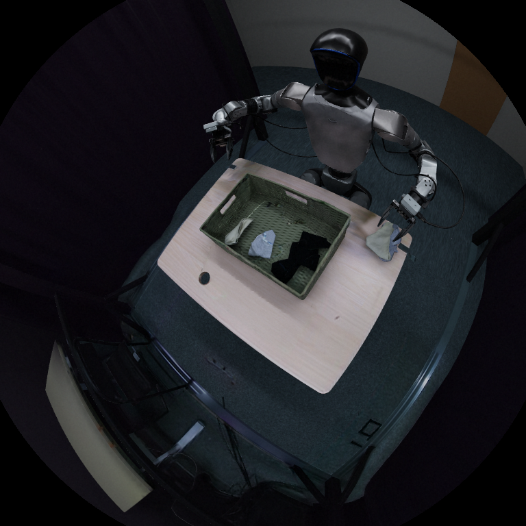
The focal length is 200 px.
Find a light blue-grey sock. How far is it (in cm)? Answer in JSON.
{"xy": [261, 240], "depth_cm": 66.7}
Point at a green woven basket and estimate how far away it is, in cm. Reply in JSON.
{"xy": [290, 218], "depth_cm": 68.7}
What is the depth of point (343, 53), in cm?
21.2
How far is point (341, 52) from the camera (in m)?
0.212
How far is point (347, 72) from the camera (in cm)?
26.6
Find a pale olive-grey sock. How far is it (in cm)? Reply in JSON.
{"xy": [376, 238], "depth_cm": 58.5}
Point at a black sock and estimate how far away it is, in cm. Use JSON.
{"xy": [307, 242], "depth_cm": 62.9}
